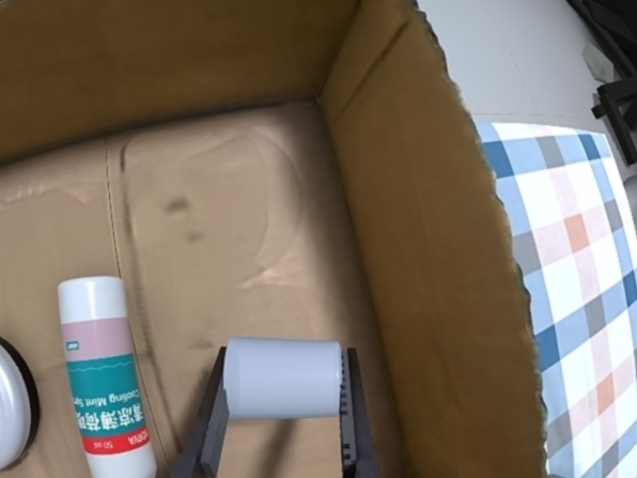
Determine the physical width of the hollow cylinder located at (x=313, y=367). I need it in centimetres. -> 4.3 cm.
If I'm looking through this camera, how far away is the hollow cylinder located at (x=313, y=367)? I need it in centimetres. -> 13.6 cm.
How far is the spray bottle located at (x=101, y=419) from where the picture was taken? I need it in centimetres. -> 13.8 cm.
